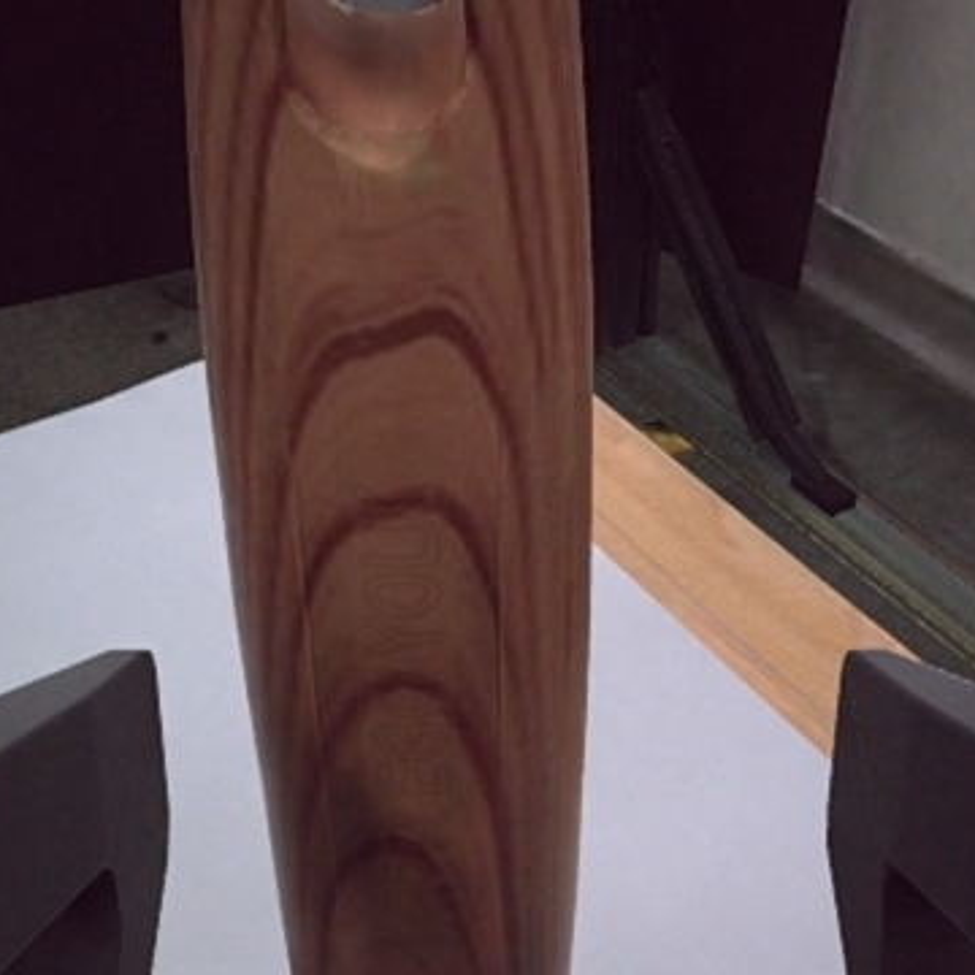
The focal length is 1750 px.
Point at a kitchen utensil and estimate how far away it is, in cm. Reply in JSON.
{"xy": [426, 226], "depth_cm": 9.2}
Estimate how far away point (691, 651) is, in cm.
63.2
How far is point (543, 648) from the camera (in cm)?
11.3
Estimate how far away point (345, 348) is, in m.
0.096
